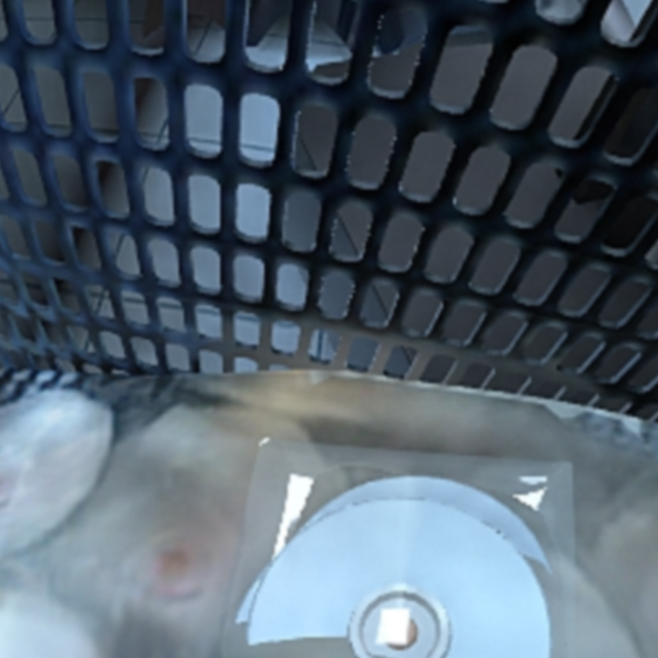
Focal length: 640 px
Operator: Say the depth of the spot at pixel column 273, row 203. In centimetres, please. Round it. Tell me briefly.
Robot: The distance from the camera to the spot at pixel column 273, row 203 is 16 centimetres.
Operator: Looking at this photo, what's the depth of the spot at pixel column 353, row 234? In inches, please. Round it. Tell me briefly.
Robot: The depth of the spot at pixel column 353, row 234 is 24 inches.
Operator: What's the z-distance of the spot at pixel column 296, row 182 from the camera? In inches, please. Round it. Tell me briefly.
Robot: The spot at pixel column 296, row 182 has a depth from the camera of 6 inches.
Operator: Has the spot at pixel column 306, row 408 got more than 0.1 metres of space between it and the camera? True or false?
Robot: true
